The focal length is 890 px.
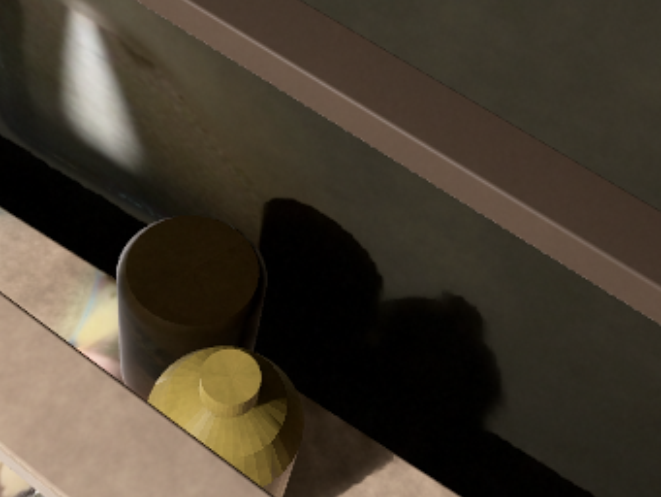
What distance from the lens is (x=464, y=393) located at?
63.2 centimetres

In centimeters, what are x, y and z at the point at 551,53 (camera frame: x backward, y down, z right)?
(-39.5, -8.4, 9.5)

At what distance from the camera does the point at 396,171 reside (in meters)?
0.502

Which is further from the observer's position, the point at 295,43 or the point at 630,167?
the point at 630,167

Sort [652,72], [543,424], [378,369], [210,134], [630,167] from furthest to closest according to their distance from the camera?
[378,369]
[543,424]
[210,134]
[630,167]
[652,72]

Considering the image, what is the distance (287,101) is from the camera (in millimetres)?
507

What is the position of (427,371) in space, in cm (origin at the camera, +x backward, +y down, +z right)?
(-63.8, 8.7, 6.8)

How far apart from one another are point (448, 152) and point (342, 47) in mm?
66

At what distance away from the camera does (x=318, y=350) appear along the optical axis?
2.298ft

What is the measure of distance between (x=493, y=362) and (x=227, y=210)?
0.679ft

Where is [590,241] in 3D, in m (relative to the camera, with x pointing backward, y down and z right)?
(-0.345, -0.002, 0.097)

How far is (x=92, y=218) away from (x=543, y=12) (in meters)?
0.472

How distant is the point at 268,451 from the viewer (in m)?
0.389

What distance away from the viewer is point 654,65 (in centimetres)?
37.5

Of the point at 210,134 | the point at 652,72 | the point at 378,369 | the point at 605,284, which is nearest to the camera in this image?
the point at 605,284

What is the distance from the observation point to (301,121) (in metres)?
0.513

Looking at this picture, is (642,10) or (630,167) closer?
(642,10)

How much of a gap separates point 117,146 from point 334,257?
183 mm

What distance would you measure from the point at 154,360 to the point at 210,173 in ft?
0.567

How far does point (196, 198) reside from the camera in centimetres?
63.4

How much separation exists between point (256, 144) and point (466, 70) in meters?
0.167

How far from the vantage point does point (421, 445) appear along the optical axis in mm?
724

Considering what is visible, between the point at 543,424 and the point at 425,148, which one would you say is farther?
the point at 543,424
